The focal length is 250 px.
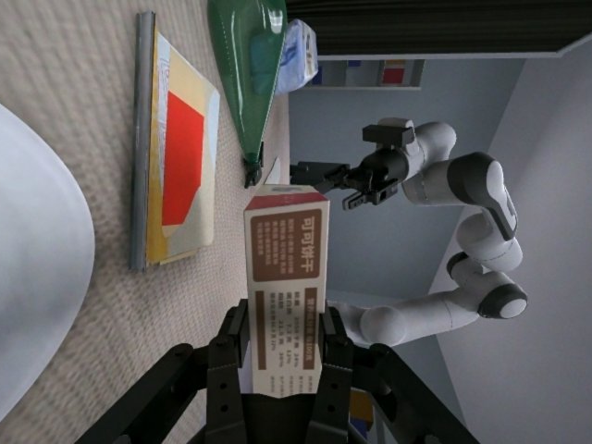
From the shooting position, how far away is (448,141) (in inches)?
20.88

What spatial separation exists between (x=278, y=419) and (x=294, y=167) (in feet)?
5.825

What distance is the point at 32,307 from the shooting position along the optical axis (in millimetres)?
135

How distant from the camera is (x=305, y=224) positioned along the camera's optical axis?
13.5 cm

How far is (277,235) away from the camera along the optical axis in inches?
5.40

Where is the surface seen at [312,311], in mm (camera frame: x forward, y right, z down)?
(149, 9, 53)

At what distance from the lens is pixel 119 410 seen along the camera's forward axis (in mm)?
89

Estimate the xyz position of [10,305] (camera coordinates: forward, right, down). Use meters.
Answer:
(0.128, -0.151, 0.044)

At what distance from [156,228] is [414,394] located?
0.751 ft

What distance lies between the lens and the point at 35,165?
125 mm

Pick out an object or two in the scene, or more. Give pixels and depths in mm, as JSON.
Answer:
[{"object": "booklet", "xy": [157, 250], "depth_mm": 234}, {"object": "green spray bottle", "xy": [241, 61], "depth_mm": 298}]

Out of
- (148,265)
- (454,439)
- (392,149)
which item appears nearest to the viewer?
(454,439)

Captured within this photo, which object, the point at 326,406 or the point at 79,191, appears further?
the point at 79,191

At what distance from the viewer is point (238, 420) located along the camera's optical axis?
0.082 m

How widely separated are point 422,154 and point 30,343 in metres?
0.568

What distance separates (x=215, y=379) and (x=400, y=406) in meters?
0.074

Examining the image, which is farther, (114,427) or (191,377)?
(191,377)

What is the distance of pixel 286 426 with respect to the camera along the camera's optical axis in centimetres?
8.6
